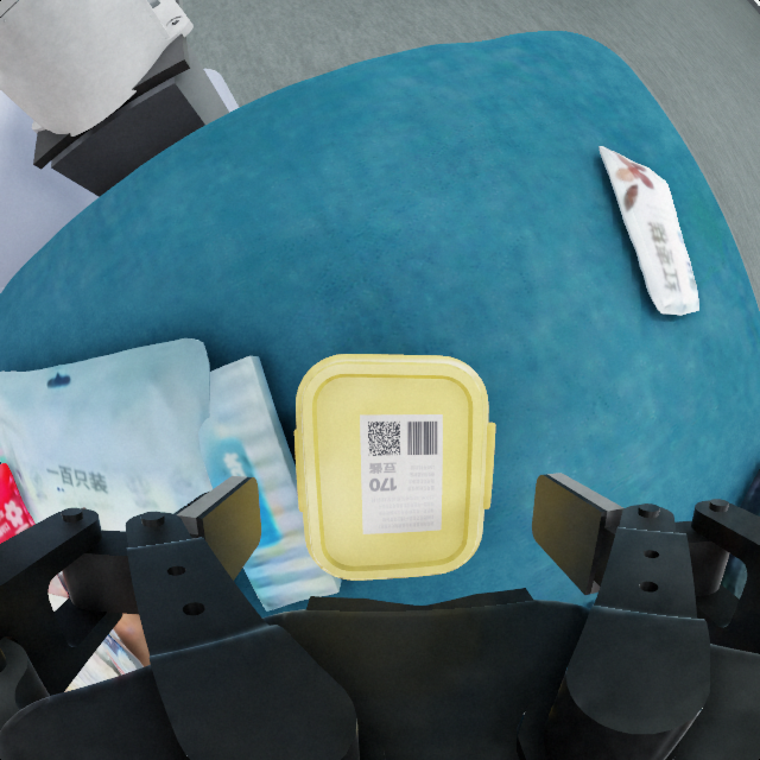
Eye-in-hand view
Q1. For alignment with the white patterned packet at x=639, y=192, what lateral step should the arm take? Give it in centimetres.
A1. 16.0 centimetres to the right

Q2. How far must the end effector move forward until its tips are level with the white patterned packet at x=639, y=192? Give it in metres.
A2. Approx. 0.067 metres

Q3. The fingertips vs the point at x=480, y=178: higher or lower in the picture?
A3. Lower

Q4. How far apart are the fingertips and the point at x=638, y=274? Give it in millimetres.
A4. Approx. 212 millimetres

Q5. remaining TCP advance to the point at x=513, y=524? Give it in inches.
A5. Approx. 3.4 inches

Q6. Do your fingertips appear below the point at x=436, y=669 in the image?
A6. No

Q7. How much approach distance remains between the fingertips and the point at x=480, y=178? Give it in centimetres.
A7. Approx. 8.7 centimetres

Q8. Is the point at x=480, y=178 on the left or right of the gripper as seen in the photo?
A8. Right

